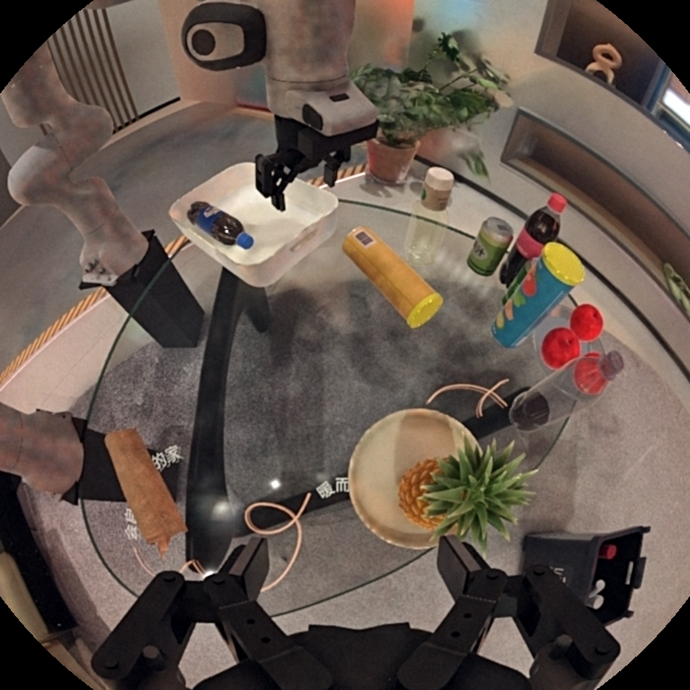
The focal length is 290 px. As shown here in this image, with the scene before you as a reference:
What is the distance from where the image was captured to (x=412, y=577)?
593 mm

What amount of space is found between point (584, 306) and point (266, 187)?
0.589 metres

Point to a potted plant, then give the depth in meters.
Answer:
[407,124], 0.856 meters

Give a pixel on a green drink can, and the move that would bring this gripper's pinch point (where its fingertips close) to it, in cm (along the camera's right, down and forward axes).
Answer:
(493, 231), offset (26.0, -30.7, 32.7)

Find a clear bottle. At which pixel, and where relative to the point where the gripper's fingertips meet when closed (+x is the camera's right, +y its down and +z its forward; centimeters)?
(429,232), offset (14.4, -30.1, 34.9)

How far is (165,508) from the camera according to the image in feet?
1.020

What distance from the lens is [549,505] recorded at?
25.98 inches

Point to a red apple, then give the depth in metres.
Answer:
(554, 344), 0.405 metres

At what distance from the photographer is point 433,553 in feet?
2.042

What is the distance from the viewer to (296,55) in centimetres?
17.2

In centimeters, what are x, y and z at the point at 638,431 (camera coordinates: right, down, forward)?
(120.8, 35.7, 74.0)

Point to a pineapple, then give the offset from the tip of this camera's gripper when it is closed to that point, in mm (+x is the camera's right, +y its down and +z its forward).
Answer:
[446,506], offset (80, 29, 84)

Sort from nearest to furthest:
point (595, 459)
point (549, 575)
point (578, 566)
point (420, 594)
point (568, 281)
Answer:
point (549, 575) → point (568, 281) → point (578, 566) → point (420, 594) → point (595, 459)

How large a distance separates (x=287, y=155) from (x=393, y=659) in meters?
0.416

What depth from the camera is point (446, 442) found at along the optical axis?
1.306 ft

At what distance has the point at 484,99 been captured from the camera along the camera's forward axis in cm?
84.1

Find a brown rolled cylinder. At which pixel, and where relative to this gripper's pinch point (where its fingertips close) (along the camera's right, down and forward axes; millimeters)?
[138,487], offset (-292, 94, 182)

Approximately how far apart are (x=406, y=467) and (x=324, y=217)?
44.8 cm

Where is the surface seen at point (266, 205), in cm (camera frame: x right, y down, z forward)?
(-19.2, -34.1, 64.6)

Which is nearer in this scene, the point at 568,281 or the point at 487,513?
the point at 487,513

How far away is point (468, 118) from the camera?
3.386ft

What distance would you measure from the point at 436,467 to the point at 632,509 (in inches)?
45.48

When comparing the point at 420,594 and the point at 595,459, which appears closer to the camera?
the point at 420,594
